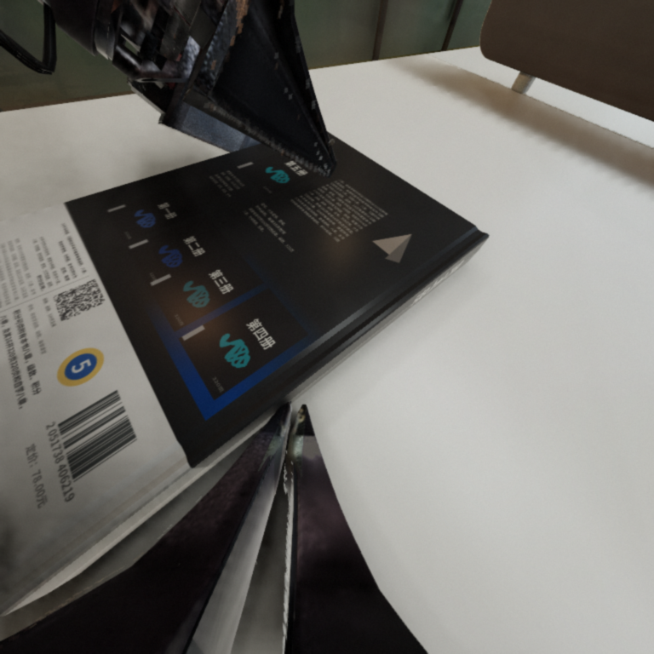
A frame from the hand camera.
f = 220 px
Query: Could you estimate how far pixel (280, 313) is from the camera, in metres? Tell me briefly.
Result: The camera is 0.104 m from pixel (280, 313).
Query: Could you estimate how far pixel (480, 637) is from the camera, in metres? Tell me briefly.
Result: The camera is 0.077 m from pixel (480, 637).
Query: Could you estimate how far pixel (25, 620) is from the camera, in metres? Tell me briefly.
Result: The camera is 0.073 m from pixel (25, 620).
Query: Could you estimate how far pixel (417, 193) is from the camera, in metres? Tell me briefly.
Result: The camera is 0.157 m from pixel (417, 193).
